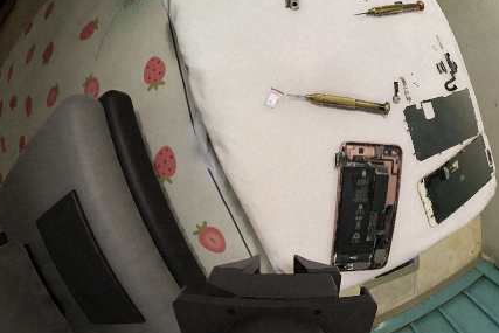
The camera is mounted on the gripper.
alignment offset from the gripper's centerline to the black display panel (cm; count left and down as positive) = (-27.3, -6.8)
horizontal and vertical TCP correction for the dark grey shield plate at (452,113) (cm; positive means left and down) = (-23.2, -15.4)
move to the point at (109,310) in tool frame (cm; positive means left and down and forward) = (24.5, 11.7, 0.7)
sideways offset of the opened phone housing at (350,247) from fingertips (cm; use signs: + is left) = -8.7
closer object to fingertips the point at (137,314) vs the brass screwdriver at (400,7) = point at (137,314)
